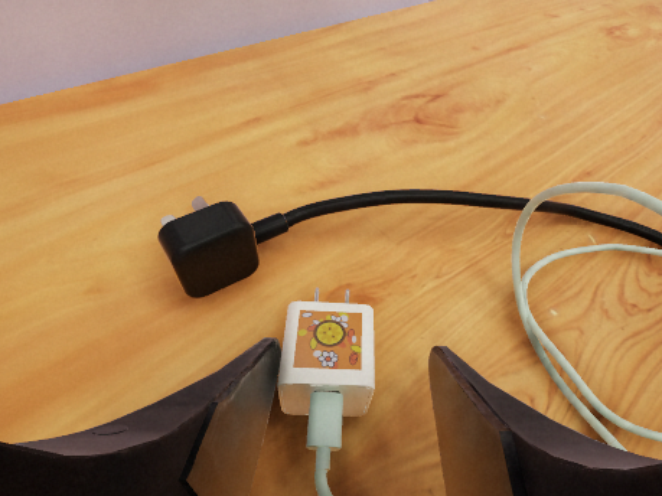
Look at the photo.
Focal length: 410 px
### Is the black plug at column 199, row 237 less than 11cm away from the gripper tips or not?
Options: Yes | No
Yes

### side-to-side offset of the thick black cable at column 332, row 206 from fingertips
Left: 1.4cm

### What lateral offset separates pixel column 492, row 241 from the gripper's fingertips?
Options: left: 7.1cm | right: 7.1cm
right: 7.1cm

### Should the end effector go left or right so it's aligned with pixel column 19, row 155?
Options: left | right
left

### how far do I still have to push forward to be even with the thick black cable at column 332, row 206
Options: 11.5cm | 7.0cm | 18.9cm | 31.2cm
7.0cm

